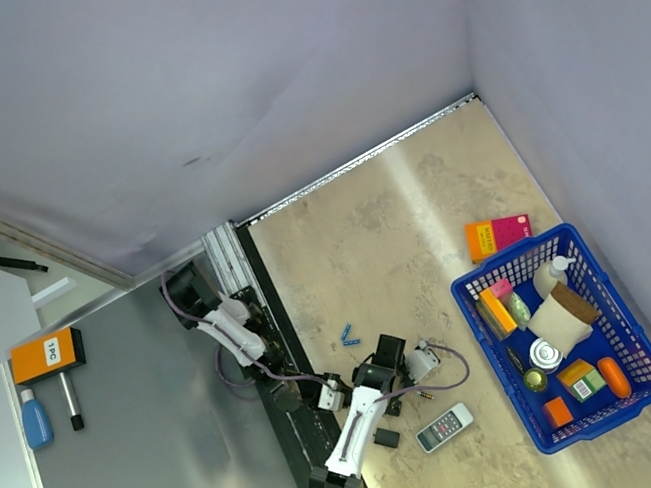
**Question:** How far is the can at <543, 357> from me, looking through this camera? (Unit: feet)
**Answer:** 5 feet

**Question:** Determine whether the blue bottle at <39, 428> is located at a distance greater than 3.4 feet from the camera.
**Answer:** yep

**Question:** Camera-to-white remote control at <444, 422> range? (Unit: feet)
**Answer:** 5 feet

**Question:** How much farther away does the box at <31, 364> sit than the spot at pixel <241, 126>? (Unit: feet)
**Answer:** 1 foot

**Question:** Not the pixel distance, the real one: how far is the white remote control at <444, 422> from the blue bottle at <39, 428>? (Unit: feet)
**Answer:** 3 feet

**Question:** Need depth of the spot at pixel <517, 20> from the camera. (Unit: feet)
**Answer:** 4 feet

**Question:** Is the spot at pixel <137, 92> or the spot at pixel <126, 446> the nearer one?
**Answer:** the spot at pixel <137, 92>

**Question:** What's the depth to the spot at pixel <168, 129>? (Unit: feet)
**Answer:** 5 feet

